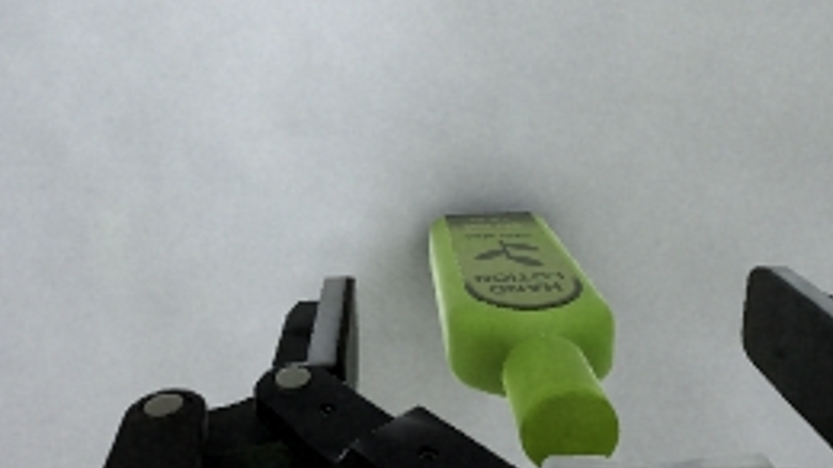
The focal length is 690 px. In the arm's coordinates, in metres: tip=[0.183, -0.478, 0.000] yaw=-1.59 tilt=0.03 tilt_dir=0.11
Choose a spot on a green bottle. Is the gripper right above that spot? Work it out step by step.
Green bottle: pixel (482, 261)
Spot straight below the gripper: (488, 192)
Gap right in the image ≈ -0.008 m
Gap up in the image ≈ -0.006 m
Image right, in the arm's axes = (cos(yaw), sin(yaw)) = (cos(-1.59), sin(-1.59)) = (-0.019, -1.000)
Image up, in the arm's axes = (-sin(yaw), cos(yaw)) = (1.000, -0.019)
Move = gap right × image right + gap up × image up = -0.008 × (-0.019, -1.000) + (-0.006) × (1.000, -0.019) = (-0.006, 0.008) m
Goal = tip + move = (0.183, -0.478) + (-0.006, 0.008) = (0.177, -0.470) m
Length of the move = √((-0.006)² + 0.008²) = 0.010 m
Lined up (within 0.02 m)? 0.010 < 0.02, so yes
